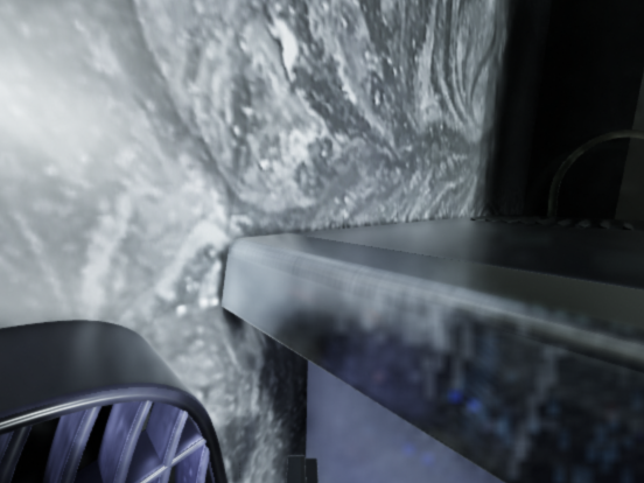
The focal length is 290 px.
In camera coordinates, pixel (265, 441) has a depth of 5.8 inches.
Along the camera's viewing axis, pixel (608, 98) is 16.1 inches out.
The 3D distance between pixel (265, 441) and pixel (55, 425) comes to 3.9 inches.
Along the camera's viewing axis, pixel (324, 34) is 5.7 inches out.
